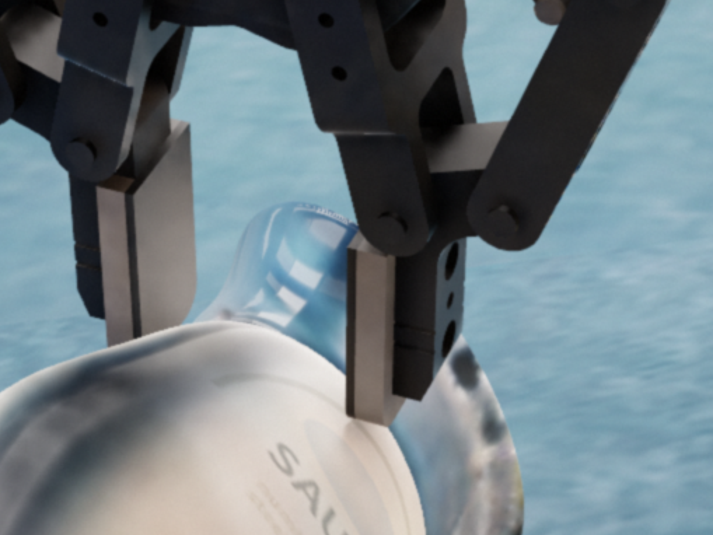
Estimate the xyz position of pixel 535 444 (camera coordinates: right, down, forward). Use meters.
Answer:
(0.036, 0.035, 0.586)

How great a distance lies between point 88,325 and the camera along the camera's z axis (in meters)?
0.642

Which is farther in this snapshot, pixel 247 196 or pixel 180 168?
pixel 247 196

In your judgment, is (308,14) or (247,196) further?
(247,196)

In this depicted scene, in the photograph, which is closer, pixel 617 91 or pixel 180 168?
pixel 617 91

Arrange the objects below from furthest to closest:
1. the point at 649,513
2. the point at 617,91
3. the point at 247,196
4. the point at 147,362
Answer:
the point at 247,196, the point at 649,513, the point at 147,362, the point at 617,91

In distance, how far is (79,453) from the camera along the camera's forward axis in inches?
16.81

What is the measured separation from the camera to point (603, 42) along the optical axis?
0.416 metres

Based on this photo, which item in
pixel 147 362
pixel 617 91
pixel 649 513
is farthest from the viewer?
pixel 649 513

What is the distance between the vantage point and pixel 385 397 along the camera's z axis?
0.475 m

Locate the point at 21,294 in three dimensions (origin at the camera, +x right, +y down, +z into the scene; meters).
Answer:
(-0.075, 0.006, 0.657)

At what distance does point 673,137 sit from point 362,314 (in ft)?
0.866

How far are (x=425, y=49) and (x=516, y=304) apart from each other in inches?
7.94

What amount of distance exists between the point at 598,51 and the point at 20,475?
102 mm

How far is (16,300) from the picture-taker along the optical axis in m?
0.654

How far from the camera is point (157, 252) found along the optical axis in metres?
0.484

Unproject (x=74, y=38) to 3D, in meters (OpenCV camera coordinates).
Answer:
(-0.043, -0.035, 0.446)

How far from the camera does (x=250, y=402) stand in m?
0.463

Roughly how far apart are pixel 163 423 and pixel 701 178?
278 mm

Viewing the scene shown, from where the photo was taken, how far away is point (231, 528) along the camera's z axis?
43.7cm

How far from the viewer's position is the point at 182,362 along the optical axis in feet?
1.515

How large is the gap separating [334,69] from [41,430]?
6.8 cm
